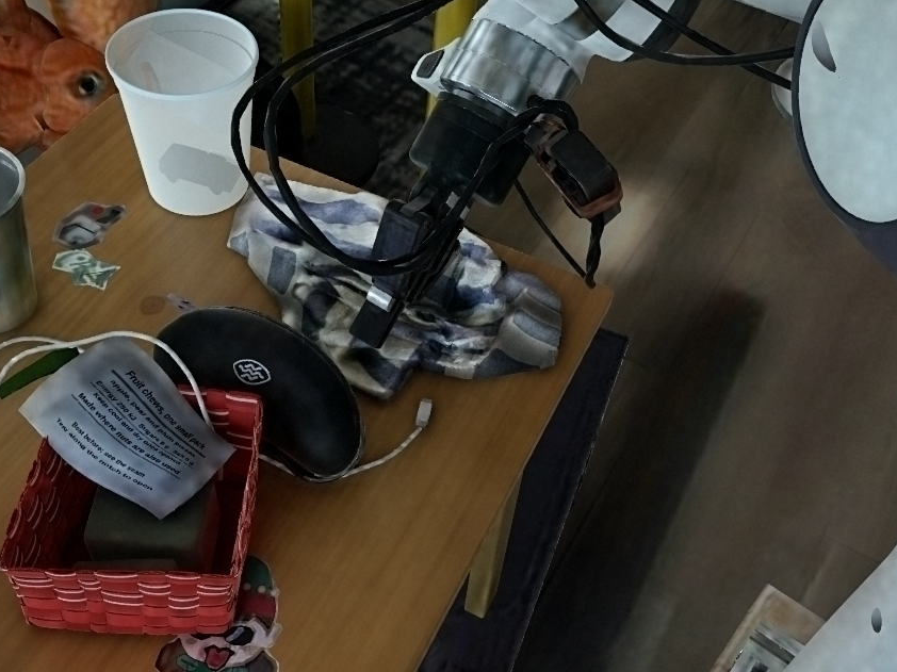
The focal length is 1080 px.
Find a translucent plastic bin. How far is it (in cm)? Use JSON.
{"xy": [188, 133], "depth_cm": 83.8}
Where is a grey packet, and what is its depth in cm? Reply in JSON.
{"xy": [137, 429], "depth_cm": 66.8}
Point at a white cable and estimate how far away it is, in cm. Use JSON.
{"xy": [14, 383], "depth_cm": 67.6}
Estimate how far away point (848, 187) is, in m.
0.302
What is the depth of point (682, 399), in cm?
202.4
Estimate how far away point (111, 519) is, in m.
0.664
